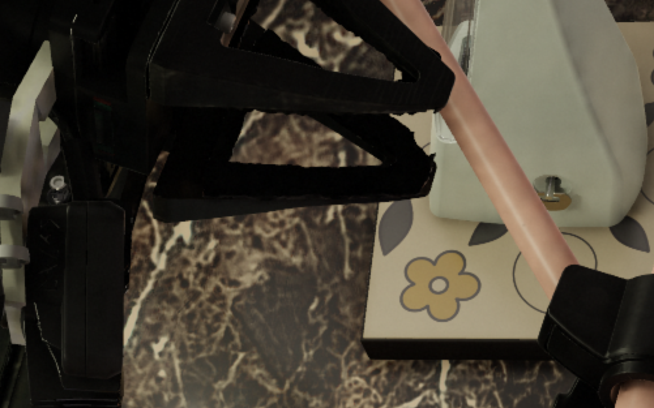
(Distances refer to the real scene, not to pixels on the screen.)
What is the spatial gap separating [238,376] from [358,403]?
0.07 m

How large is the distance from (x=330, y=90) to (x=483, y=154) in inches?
2.91

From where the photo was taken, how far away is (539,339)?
1.755ft

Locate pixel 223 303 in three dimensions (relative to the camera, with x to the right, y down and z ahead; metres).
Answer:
(-0.056, 0.054, 1.053)

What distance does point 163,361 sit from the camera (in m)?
1.04

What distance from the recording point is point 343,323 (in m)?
1.03

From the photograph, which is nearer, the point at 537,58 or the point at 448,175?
the point at 537,58

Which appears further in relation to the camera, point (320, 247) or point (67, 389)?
point (320, 247)

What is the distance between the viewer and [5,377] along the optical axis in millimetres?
1060

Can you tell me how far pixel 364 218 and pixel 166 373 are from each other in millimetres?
139

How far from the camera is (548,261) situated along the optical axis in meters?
0.55

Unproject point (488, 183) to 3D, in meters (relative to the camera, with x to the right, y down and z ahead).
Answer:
(0.047, -0.006, 0.566)

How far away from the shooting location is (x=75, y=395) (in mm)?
500

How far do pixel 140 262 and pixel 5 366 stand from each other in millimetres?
93

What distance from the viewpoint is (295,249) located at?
1065 millimetres

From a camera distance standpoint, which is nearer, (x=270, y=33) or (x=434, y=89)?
(x=434, y=89)

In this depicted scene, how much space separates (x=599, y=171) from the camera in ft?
3.22
